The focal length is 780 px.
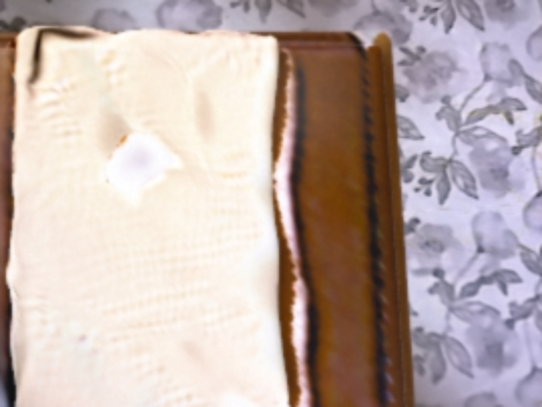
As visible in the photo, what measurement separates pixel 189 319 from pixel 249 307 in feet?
0.08

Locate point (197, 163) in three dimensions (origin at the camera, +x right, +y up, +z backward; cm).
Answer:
(-3.0, 1.6, -32.1)

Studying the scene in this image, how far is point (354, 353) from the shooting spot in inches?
13.45

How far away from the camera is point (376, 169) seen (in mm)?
348

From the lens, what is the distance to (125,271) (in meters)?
0.31

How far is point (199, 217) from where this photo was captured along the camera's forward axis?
0.32 m

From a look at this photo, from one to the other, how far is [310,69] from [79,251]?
12.6 cm

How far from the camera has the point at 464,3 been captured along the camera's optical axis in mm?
930

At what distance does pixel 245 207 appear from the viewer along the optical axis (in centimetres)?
32.7

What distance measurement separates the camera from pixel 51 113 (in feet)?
1.02

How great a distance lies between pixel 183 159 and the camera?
0.32 metres

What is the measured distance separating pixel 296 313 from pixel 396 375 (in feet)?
0.18

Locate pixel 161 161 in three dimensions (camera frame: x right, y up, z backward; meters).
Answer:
(-0.045, 0.017, -0.324)

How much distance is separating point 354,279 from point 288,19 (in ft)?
1.89

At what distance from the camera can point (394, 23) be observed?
0.90 meters

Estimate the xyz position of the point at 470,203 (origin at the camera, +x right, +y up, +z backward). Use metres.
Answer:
(0.235, -0.001, -0.913)

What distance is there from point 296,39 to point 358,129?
0.159 ft
